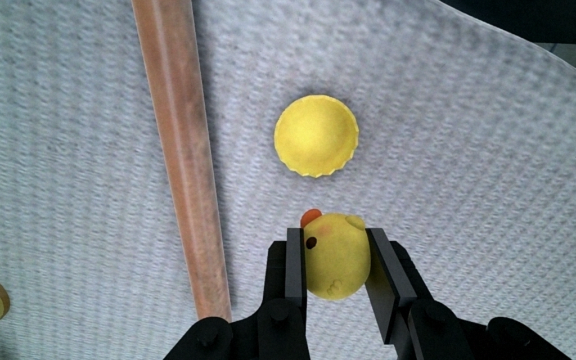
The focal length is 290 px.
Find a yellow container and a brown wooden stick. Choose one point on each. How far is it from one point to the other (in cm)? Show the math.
Yellow container: at (316, 130), depth: about 17.6 cm
Brown wooden stick: at (156, 19), depth: about 12.8 cm
Gap in the image plane: about 8.5 cm
Depth gap = 17.6 - 12.8 = 4.8 cm
Total distance = sqrt(gap in the image plane^2 + depth gap^2) = sqrt(8.5^2 + 4.8^2) = 9.8 cm
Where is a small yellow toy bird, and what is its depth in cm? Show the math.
Location: (345, 259)
Edges: (332, 213), (341, 299)
Size in pixels = sqrt((341 - 332)^2 + (299 - 213)^2) = 86 px
Actual size: about 3.2 cm
Depth = focal length * actual size / size in pixels = 290 * 3.2 / 86 = 10.8 cm
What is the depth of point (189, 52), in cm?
14.0
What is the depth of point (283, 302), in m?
0.083
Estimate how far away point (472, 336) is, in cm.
7.9
